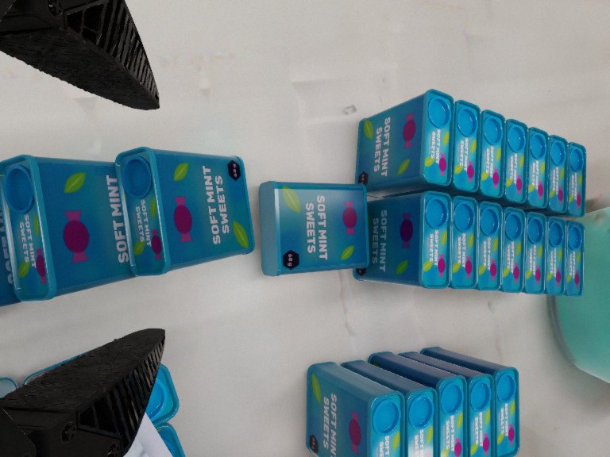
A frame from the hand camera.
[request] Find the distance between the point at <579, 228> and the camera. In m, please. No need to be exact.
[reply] 0.48
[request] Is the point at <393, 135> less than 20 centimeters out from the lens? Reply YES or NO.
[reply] NO.
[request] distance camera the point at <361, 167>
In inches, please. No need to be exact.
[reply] 17
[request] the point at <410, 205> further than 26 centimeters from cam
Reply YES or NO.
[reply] YES.
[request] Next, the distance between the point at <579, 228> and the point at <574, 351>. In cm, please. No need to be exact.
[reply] 22
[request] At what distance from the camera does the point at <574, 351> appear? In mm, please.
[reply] 588
